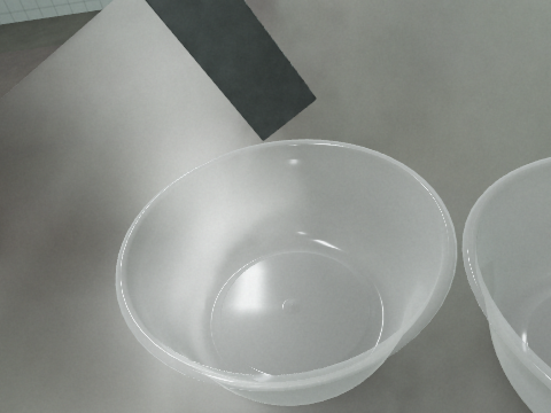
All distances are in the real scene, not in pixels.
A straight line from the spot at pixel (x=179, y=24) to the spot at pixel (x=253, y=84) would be 1.2 inches long.
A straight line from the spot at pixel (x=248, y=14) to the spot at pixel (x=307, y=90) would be 1.3 inches long.
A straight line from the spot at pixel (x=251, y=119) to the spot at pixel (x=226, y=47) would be 1.0 inches long.
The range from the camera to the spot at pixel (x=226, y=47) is 5.7 inches.
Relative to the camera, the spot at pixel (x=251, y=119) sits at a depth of 6.1 inches.
